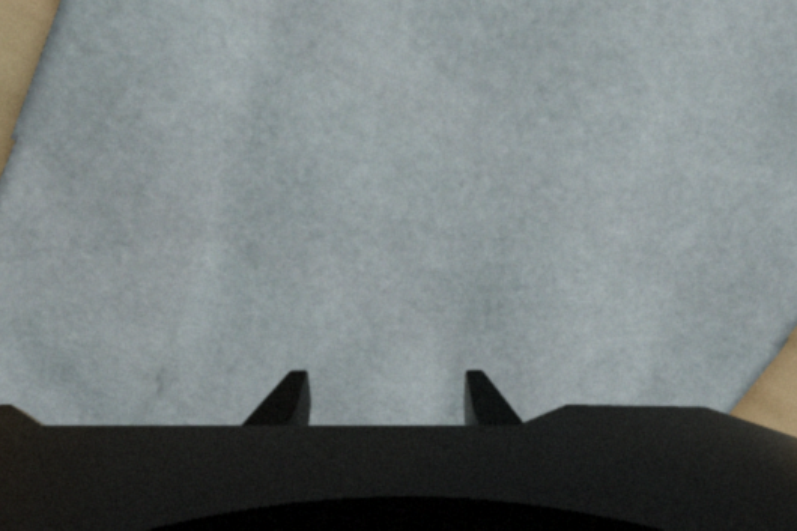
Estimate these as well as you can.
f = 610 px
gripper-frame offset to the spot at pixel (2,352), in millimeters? left by 149 mm; down by 57 mm; forward by 81 mm
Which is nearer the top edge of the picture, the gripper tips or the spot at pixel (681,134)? the spot at pixel (681,134)
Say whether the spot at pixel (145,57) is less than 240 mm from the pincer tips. yep
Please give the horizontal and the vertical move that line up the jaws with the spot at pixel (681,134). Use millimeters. right by 101 mm; up by 20 mm
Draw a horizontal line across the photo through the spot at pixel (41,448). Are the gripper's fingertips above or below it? above
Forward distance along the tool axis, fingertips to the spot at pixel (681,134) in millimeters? around 107 mm
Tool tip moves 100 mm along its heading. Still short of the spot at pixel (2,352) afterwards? nope
